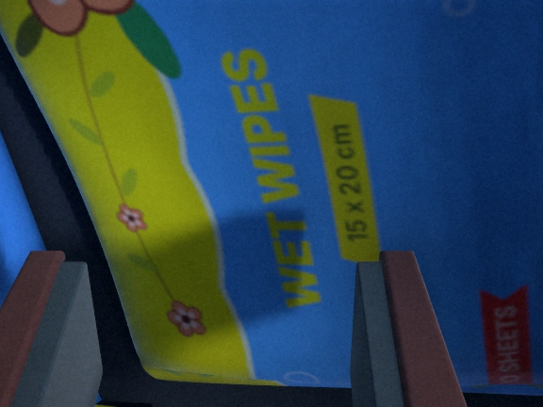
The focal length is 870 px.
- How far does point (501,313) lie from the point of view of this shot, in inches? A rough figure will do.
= 5
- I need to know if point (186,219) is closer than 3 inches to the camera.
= no
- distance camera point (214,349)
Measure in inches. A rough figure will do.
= 6
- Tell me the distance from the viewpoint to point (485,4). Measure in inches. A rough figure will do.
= 4
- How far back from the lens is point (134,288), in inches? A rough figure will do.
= 6
